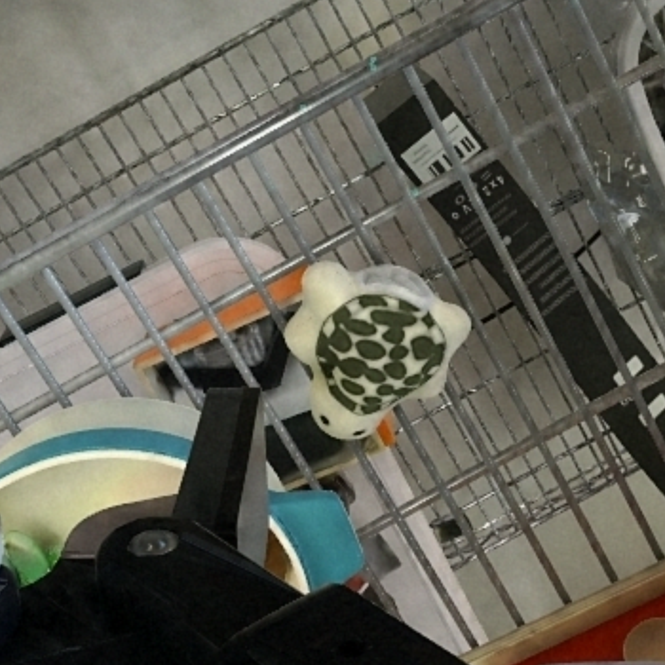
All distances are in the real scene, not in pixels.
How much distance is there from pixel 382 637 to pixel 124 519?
0.153ft

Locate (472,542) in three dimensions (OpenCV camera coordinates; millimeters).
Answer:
(53, 79, 428)

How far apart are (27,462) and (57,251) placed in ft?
0.246

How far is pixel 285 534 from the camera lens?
14.02 inches

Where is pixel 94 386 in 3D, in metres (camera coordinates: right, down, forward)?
(-0.175, 0.039, 0.837)

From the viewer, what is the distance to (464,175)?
1.266ft

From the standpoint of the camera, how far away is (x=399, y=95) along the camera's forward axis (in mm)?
869

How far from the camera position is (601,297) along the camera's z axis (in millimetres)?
901

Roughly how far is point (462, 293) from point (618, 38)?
50.3cm

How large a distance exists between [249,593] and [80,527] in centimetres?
3.1

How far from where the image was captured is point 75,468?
405 millimetres

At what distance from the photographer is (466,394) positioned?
1048mm

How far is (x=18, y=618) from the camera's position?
10.9cm

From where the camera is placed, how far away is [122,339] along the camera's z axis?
827 millimetres

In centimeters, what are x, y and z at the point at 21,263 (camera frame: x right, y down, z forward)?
(-10.4, -2.3, 38.0)

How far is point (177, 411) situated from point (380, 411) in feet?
0.228

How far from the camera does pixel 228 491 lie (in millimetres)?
128
